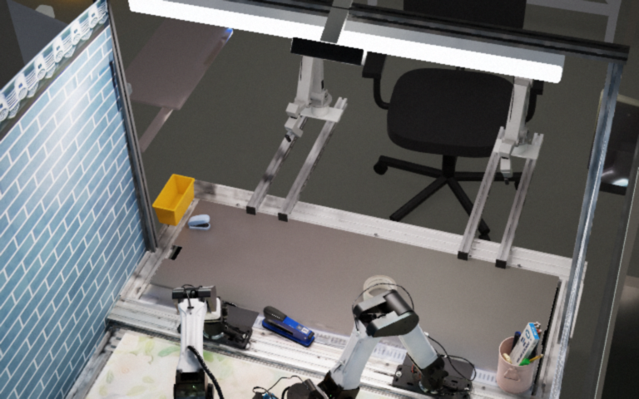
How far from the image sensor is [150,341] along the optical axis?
290.3 centimetres

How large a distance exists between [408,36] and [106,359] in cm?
124.3

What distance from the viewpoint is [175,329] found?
2930 millimetres

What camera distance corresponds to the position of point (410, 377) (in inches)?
108.91

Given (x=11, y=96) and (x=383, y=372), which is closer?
(x=11, y=96)

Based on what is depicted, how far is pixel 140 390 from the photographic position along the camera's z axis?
9.132 feet

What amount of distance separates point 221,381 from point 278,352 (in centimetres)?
17.5

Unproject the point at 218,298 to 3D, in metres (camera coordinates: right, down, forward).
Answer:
(-0.265, 0.259, 2.786)

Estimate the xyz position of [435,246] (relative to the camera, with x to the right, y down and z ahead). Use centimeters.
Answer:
(34.2, 13.9, 312.6)

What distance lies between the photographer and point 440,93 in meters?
4.10

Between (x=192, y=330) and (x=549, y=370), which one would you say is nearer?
(x=192, y=330)

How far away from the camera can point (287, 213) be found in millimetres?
3202

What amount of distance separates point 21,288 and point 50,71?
0.51m

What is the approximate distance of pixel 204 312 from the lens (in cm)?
248.1

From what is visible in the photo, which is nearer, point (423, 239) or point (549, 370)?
point (549, 370)

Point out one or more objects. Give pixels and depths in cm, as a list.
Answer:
- pink cup [523, 379]: 268.9 cm
- blue stapler [274, 320]: 287.9 cm
- yellow plastic tub [170, 208]: 327.7 cm

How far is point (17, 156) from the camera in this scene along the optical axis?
2.34m

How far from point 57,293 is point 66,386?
314 millimetres
